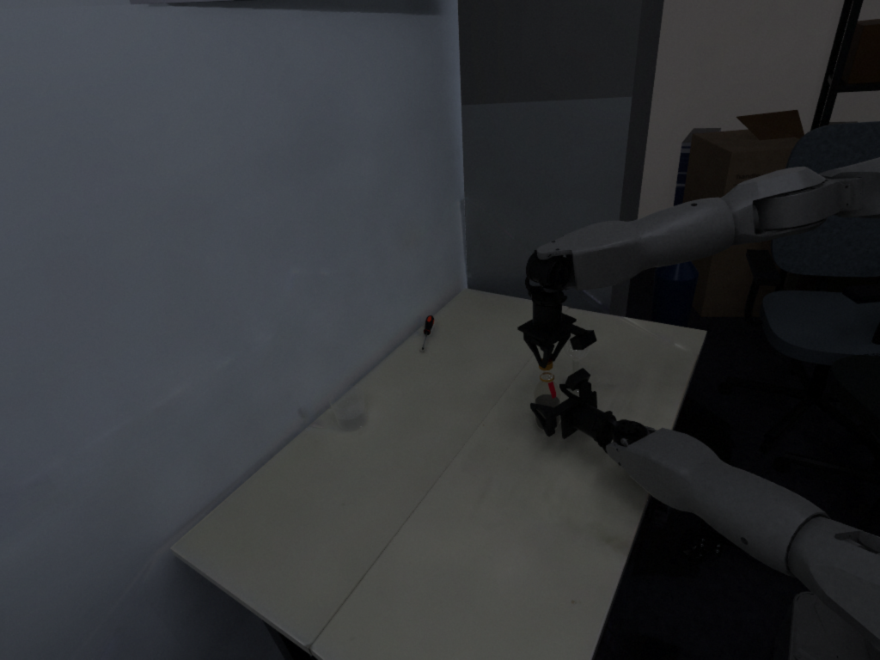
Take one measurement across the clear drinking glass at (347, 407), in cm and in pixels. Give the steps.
Physical size ~ 11.0 cm
Edge pixels: (344, 387), (352, 430)
Apparent size = sqrt((352 - 344)**2 + (430 - 387)**2) = 44 px
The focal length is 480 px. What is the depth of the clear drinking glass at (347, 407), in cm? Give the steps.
Distance from the camera = focal length * physical size / apparent size = 480 * 11.0 / 44 = 120.0 cm
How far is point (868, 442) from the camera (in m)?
1.78
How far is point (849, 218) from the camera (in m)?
1.81
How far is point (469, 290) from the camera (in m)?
1.76
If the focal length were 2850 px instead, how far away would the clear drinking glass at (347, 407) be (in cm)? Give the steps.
Distance from the camera = focal length * physical size / apparent size = 2850 * 11.0 / 44 = 712.5 cm
